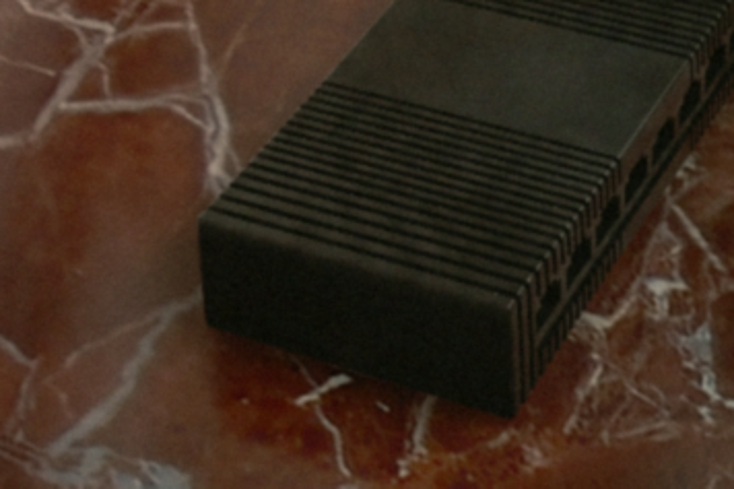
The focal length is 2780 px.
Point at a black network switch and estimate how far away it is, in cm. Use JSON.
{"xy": [456, 182], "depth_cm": 53.7}
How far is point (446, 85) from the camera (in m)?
0.56
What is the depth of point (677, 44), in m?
0.57
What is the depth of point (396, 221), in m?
0.53
